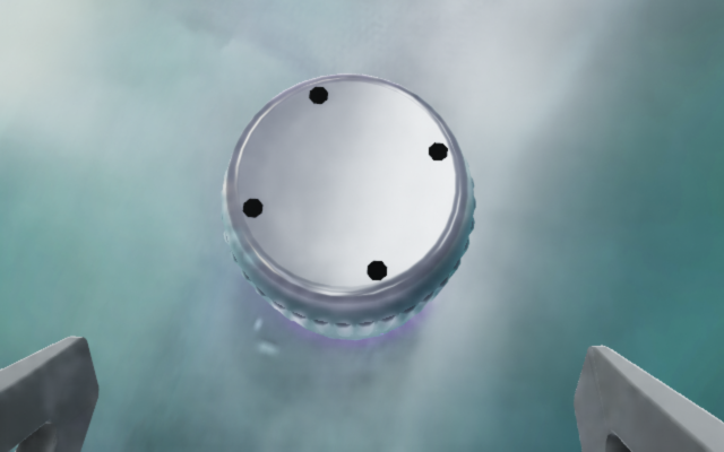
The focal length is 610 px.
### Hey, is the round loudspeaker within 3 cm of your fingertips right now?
no

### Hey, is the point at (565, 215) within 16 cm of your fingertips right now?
yes

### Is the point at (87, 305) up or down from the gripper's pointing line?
down

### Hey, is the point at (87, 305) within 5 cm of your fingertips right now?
no

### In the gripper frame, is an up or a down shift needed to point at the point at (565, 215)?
down

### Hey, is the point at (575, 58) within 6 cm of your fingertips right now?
no

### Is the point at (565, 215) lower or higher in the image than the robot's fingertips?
higher

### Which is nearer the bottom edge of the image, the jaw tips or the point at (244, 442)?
the point at (244, 442)

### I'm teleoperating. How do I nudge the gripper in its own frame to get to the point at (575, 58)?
7.4 cm right, then 2.4 cm up, then 12.8 cm forward

